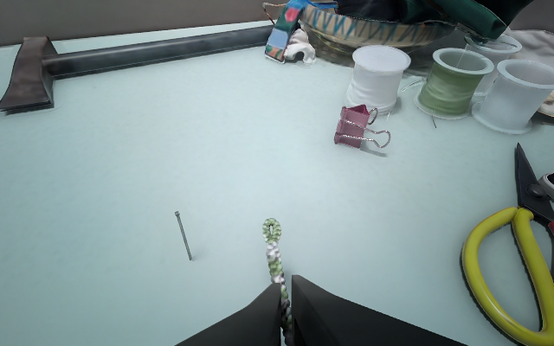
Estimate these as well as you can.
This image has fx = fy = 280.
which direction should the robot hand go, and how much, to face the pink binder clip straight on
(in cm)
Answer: 5.3 cm to the right and 5.3 cm up
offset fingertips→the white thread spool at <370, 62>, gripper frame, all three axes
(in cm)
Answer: 7.6 cm to the right, 11.1 cm up and 16.0 cm forward
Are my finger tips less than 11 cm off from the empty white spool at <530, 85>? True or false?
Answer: false
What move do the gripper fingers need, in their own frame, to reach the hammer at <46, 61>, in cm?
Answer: 23.8 cm to the left, 12.4 cm up and 21.4 cm forward
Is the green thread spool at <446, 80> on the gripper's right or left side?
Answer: right
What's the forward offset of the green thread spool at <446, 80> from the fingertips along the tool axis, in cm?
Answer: 16.4 cm
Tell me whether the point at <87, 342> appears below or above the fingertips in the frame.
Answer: below
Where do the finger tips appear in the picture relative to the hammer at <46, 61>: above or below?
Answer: below
